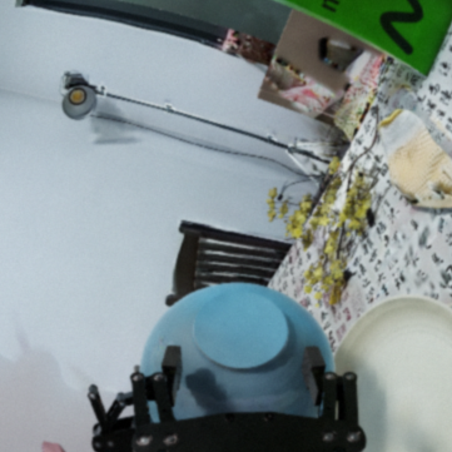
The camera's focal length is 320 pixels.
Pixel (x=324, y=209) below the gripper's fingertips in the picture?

No

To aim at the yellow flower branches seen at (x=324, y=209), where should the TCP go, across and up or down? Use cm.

Right by 13.9 centimeters / up by 1.0 centimeters

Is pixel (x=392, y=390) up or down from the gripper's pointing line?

Down

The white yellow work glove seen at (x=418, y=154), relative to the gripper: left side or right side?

Right

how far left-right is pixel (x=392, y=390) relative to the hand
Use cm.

Right by 13.2 centimeters

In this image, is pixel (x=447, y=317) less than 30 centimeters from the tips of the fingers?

Yes

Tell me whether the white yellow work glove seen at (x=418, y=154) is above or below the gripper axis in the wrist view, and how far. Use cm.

Up by 10.6 centimeters

